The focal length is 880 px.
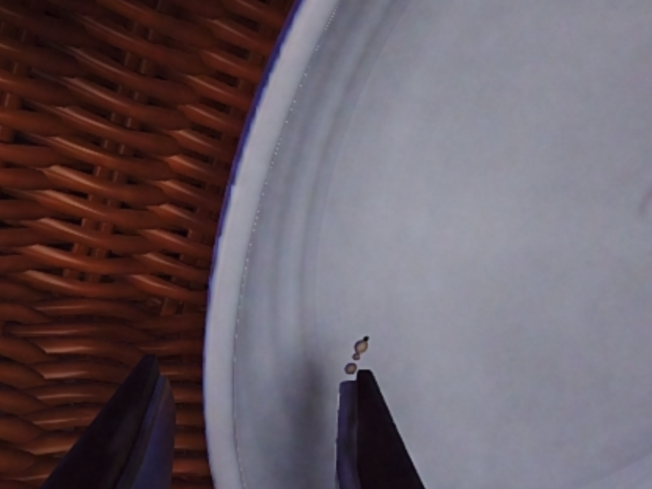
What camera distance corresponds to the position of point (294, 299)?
0.441 feet

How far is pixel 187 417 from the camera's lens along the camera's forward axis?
0.168m

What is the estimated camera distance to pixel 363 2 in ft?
0.380

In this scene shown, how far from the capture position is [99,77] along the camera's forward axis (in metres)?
0.156

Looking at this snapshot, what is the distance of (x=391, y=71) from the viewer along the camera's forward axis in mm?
127

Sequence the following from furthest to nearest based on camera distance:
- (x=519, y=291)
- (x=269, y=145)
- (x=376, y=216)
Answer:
(x=519, y=291) > (x=376, y=216) > (x=269, y=145)

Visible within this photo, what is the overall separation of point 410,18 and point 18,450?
0.308ft

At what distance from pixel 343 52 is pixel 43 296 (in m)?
0.082

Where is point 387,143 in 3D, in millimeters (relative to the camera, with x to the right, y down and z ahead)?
(9, -15, 132)

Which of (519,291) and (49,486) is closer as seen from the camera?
(49,486)

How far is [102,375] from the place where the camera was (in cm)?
16.2

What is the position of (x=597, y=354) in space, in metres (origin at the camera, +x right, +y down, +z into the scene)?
(0.056, 0.023, 0.179)

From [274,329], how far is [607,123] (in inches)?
2.67

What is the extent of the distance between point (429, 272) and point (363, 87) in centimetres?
3.7

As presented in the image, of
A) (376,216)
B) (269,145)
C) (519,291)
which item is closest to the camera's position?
(269,145)

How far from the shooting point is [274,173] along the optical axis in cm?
11.7

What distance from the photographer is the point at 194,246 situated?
0.174 metres

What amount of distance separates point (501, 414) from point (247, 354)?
6.9 cm

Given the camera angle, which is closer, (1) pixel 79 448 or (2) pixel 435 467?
(1) pixel 79 448

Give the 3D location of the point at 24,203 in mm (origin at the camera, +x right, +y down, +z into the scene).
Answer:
(-53, -7, 158)

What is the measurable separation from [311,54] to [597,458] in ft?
0.461

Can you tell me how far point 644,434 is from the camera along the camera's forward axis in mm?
202

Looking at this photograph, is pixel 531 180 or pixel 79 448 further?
pixel 531 180
